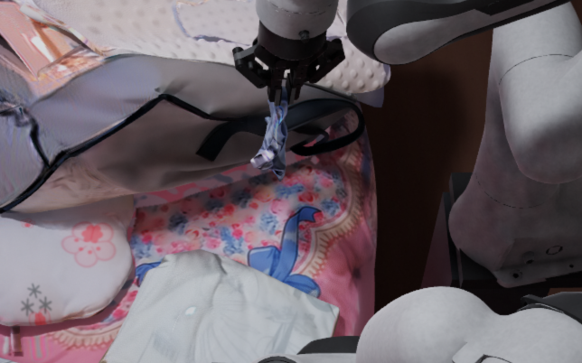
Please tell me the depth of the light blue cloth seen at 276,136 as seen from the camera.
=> About 1.74 m.
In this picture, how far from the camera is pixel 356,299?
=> About 2.00 m.
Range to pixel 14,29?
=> About 1.81 m.
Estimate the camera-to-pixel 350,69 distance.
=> About 1.92 m.
